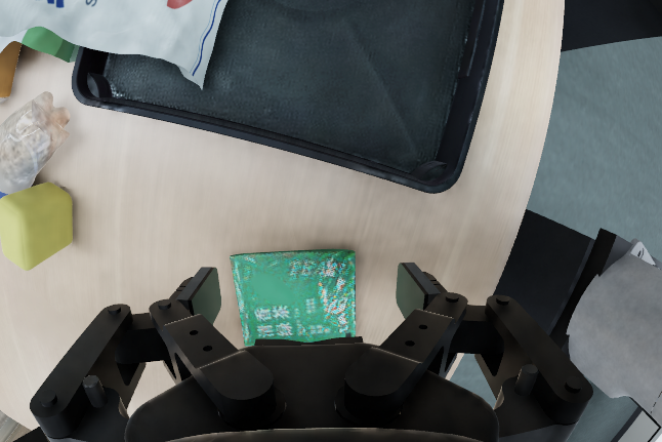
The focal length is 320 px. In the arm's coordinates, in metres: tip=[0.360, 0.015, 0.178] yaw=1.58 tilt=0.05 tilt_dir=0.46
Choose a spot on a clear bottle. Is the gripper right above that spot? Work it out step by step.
Clear bottle: at (25, 139)
Where the gripper would land: (304, 225)
Gap right in the image ≈ -0.198 m
Gap up in the image ≈ 0.083 m
Image right, in the arm's axes = (cos(yaw), sin(yaw)) = (cos(1.58), sin(1.58)) = (-0.009, 1.000)
Image up, in the arm's axes = (-sin(yaw), cos(yaw)) = (-1.000, -0.009)
Move = gap right × image right + gap up × image up = -0.198 × (-0.009, 1.000) + 0.083 × (-1.000, -0.009) = (-0.081, -0.199) m
Goal = tip + move = (0.360, 0.015) + (-0.081, -0.199) = (0.279, -0.184) m
Length of the move = √((-0.081)² + (-0.199)²) = 0.215 m
Lined up (within 0.02 m)? 0.215 ≥ 0.02, so no
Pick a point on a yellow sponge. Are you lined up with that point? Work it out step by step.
Yellow sponge: at (41, 218)
Where the gripper would land: (304, 225)
Gap right in the image ≈ -0.199 m
Gap up in the image ≈ 0.023 m
Image right, in the arm's axes = (cos(yaw), sin(yaw)) = (cos(1.58), sin(1.58)) = (-0.009, 1.000)
Image up, in the arm's axes = (-sin(yaw), cos(yaw)) = (-1.000, -0.009)
Move = gap right × image right + gap up × image up = -0.199 × (-0.009, 1.000) + 0.023 × (-1.000, -0.009) = (-0.021, -0.199) m
Goal = tip + move = (0.360, 0.015) + (-0.021, -0.199) = (0.339, -0.184) m
Length of the move = √((-0.021)² + (-0.199)²) = 0.200 m
Lined up (within 0.02 m)? 0.200 ≥ 0.02, so no
